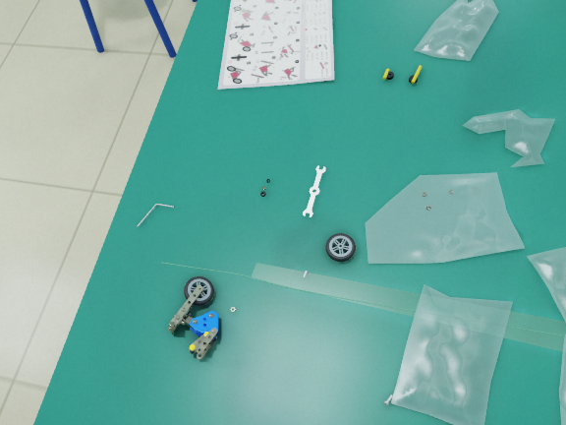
> Camera distance of the clear plastic sheet at 457,218? Answer in centimetres. Round it. Answer in JSON.
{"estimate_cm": 58}
> Depth estimate for the spot at pixel 29,334, please. Answer in centimetres. Round it. Answer in JSON.
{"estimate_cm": 135}
> What is the distance between the clear plastic sheet at 457,218 and the clear wrapper at 521,134, measured point to point? Answer in centimetres. Round it. Answer in JSON.
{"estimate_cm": 15}
> Check if the spot at pixel 161,279 is closer to camera than the clear plastic bag at 473,24. Answer in JSON.
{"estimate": true}
> How far off is the clear wrapper at 521,134 from whoever took this picture? Answer in centimetres. Round it. Answer in JSON.
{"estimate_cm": 62}
> So how far away from us is the spot at pixel 356,253 in this picture? Answer in centimetres. Round it. Answer in JSON.
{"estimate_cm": 58}
> How far away from the viewer does the spot at pixel 31,215 sit? Answer in centimetres. Round it. Answer in JSON.
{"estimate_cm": 153}
